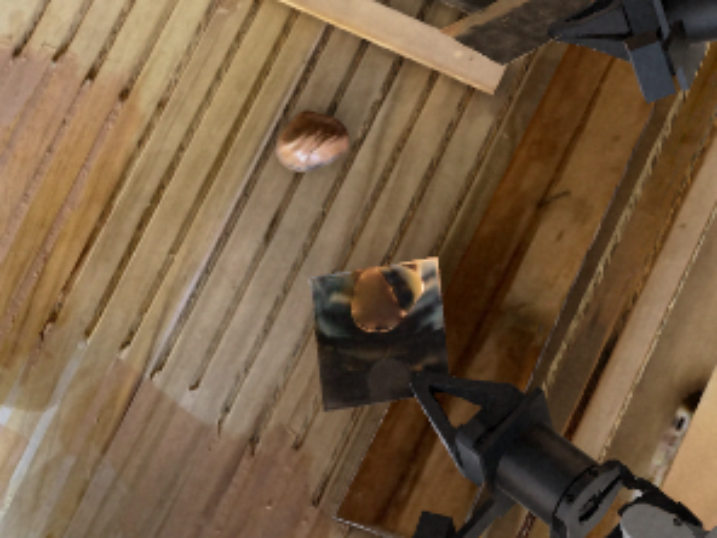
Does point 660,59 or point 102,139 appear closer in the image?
point 660,59

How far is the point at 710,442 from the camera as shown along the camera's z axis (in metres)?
2.72

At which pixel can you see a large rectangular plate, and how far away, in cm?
(354, 357), 265.9 cm

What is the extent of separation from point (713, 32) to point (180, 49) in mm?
443

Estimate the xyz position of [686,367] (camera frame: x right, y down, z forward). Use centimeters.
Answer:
(25.0, 7.5, 278.3)

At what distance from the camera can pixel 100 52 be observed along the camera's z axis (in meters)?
2.82

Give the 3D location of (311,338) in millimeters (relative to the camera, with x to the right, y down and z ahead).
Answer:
(-36, 52, 2746)

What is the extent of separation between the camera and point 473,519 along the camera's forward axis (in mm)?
2567

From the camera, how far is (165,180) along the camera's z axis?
9.153 ft

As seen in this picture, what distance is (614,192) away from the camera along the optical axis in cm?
276.6

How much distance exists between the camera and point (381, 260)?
2768 mm

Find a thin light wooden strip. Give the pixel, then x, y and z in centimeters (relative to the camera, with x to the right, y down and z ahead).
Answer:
[374, 15], at (1.2, -19.7, 282.9)

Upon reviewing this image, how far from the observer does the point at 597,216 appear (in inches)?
108.41

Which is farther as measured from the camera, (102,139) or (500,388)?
(102,139)

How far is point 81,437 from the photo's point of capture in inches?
106.98

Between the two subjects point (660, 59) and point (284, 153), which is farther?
point (284, 153)

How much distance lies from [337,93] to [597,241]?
0.761 ft

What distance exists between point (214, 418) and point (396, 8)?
362 millimetres

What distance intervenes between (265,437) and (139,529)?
0.12 m
